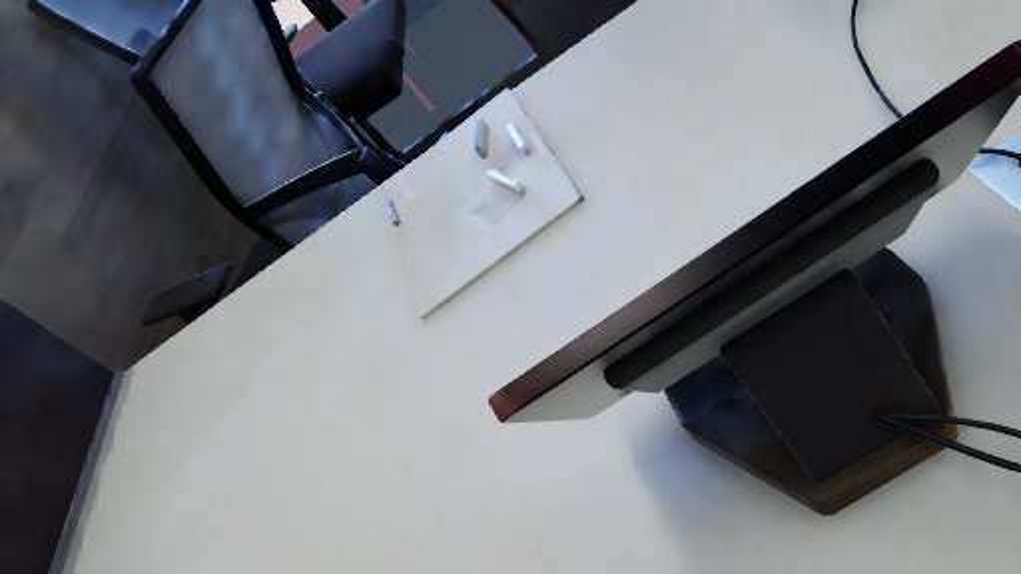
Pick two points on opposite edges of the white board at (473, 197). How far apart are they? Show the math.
Physical size: about 19.2 cm
Edges: (403, 251), (546, 143)
Apparent size = sqrt((546 - 403)^2 + (251 - 143)^2) = 179 px
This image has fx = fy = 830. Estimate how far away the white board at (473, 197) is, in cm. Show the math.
Distance from the camera = focal length * physical size / apparent size = 830 * 19.2 / 179 = 89.0 cm
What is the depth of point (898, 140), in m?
0.326
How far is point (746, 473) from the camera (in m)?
0.492
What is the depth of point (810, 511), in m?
0.454
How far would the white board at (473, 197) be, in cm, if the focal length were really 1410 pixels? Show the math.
Distance from the camera = focal length * physical size / apparent size = 1410 * 19.2 / 179 = 151.2 cm
